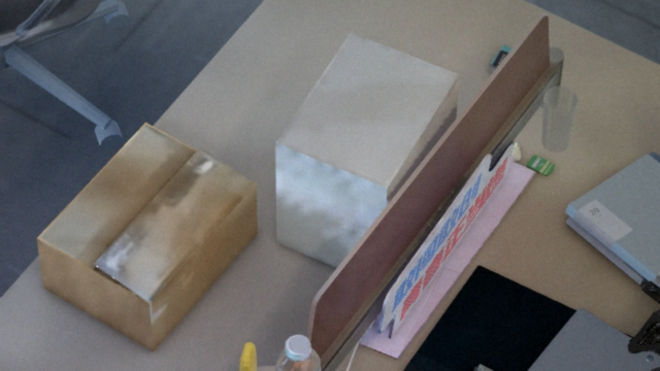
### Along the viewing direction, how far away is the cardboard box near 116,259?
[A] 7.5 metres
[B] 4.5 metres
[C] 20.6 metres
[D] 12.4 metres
[B]

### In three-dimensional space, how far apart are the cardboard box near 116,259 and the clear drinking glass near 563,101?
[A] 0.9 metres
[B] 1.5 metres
[A]

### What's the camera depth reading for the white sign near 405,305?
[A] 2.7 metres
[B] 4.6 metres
[B]

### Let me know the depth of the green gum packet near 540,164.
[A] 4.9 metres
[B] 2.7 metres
[A]

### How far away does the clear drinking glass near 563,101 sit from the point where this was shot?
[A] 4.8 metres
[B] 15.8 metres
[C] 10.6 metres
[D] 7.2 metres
[A]

